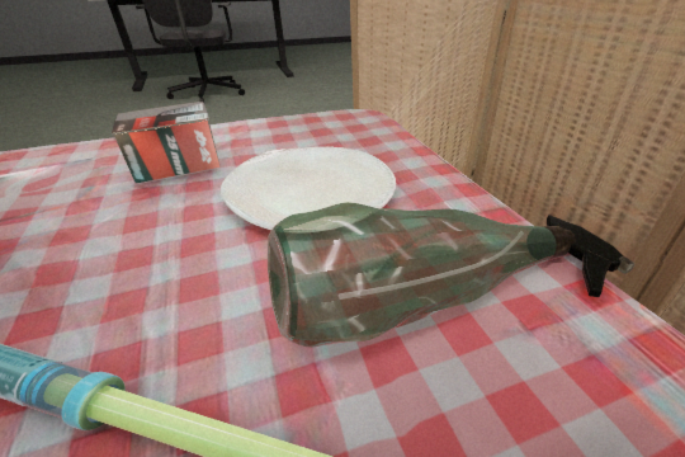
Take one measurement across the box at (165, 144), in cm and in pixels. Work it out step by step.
True size ≈ 6.4 cm
Endpoints: (162, 127), (172, 177)
Size in pixels = √((172 - 162)² + (177 - 127)²) = 51 px
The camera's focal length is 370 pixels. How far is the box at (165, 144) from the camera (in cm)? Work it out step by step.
Depth = focal length × true size / size in pixels = 370 × 6.4 / 51 = 46.4 cm
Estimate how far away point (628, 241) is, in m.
0.534
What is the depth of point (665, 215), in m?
0.464
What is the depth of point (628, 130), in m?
0.516
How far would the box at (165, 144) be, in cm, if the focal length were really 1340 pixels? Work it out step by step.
Depth = focal length × true size / size in pixels = 1340 × 6.4 / 51 = 168.2 cm
